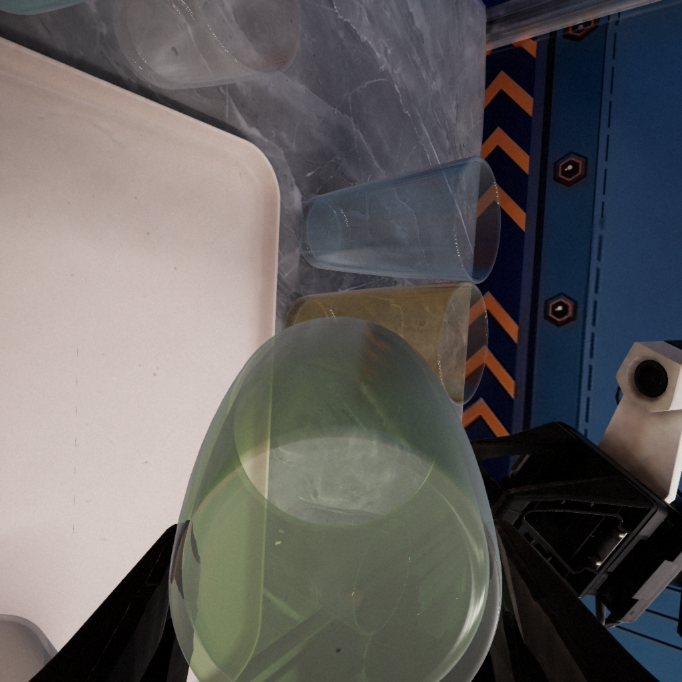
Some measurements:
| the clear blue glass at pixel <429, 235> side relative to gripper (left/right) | right |
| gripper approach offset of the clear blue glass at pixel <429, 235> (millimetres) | 242 |
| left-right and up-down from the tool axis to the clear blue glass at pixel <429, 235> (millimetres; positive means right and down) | (61, 22) |
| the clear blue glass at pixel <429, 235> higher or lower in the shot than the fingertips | higher |
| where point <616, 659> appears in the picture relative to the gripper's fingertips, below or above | below |
